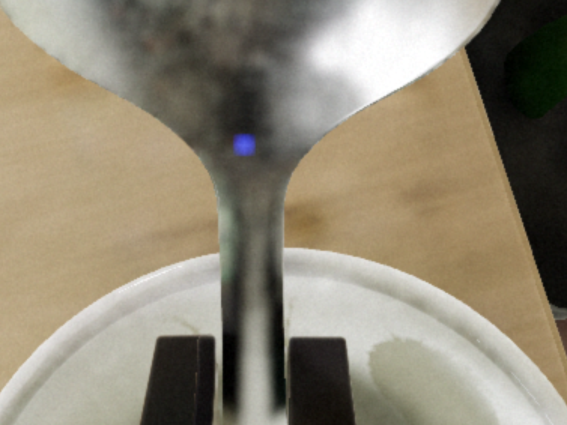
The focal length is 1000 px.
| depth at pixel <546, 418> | 4.7in |
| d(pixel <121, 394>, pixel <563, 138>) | 31.5in |
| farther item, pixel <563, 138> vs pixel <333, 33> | Pixel <563, 138> |
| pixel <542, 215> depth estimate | 32.7in |
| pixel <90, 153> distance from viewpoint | 9.1in |
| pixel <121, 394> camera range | 6.6in |
